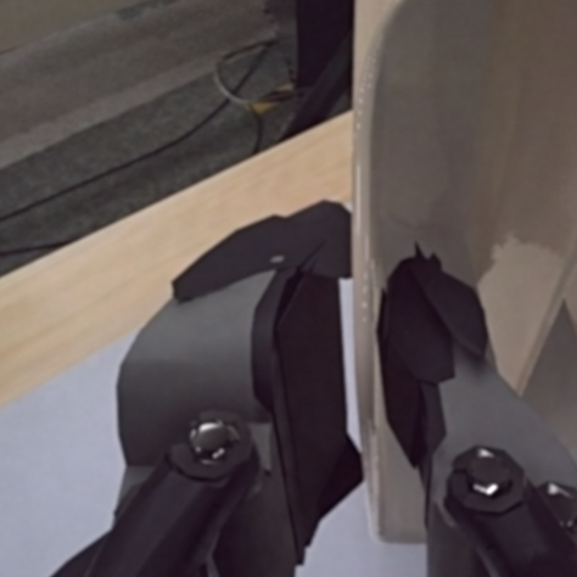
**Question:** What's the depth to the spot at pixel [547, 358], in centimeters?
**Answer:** 19.7 centimeters.

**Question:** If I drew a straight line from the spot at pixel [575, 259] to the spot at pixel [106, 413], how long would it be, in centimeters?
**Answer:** 21.8 centimeters.

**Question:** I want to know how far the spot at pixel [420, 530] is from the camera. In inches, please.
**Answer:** 7.0 inches.

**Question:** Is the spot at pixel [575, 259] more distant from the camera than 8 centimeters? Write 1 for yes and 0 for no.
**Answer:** 1

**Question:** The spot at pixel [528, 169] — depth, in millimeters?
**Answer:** 135 millimeters.

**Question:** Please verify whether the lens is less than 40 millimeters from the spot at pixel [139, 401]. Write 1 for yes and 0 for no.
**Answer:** 0

